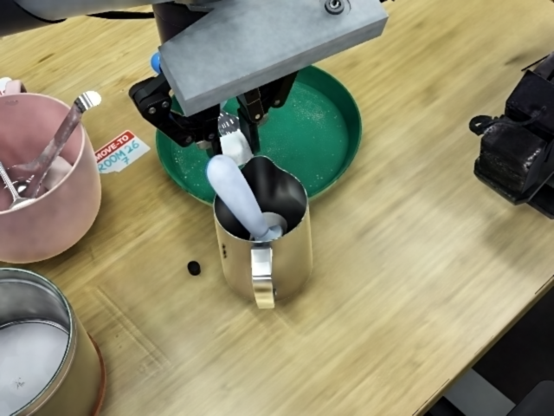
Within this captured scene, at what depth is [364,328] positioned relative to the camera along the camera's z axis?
0.537m

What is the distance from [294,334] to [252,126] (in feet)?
0.544

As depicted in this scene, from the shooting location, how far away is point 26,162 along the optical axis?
634mm

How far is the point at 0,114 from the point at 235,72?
0.291 m

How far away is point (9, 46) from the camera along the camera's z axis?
75.3 centimetres

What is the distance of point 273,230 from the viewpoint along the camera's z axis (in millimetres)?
538

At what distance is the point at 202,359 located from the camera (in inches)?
20.81

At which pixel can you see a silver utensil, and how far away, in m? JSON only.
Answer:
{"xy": [31, 171], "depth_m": 0.602}

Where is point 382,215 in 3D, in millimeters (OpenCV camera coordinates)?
(89, 6, 598)

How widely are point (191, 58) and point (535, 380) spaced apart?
110.4cm

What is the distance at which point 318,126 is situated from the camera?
0.655m

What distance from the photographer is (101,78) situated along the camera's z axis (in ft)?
2.350

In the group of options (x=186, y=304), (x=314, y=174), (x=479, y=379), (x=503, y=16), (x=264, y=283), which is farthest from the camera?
(x=479, y=379)

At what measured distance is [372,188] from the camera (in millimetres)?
615

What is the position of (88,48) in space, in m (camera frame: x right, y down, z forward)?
(-0.198, -0.168, 0.745)

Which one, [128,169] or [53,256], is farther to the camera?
[128,169]

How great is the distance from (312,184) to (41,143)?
0.792ft

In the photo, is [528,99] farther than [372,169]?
No
